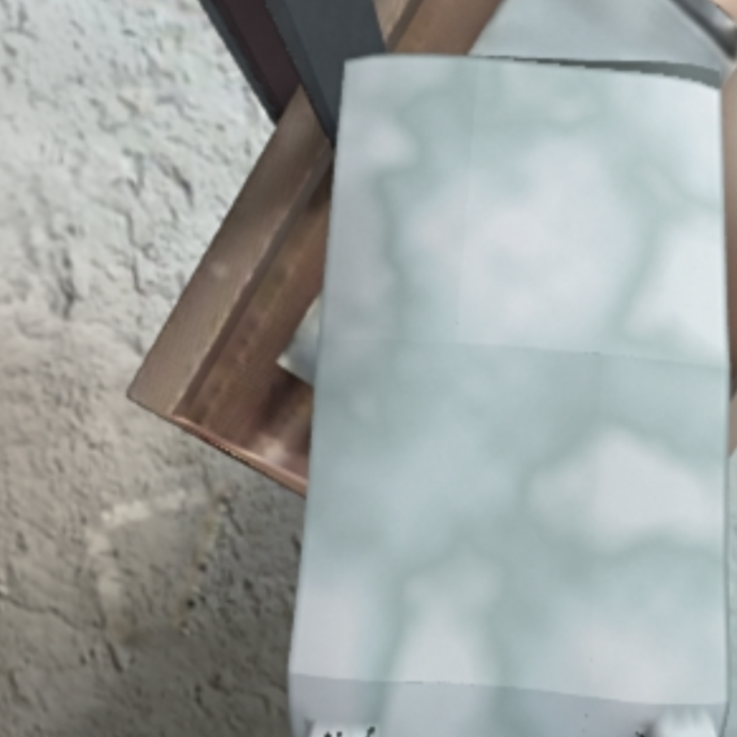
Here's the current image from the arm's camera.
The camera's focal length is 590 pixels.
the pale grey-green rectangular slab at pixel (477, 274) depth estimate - 7.4 centimeters
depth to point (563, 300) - 7.2 centimeters
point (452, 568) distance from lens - 6.4 centimeters
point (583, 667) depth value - 5.7 centimeters
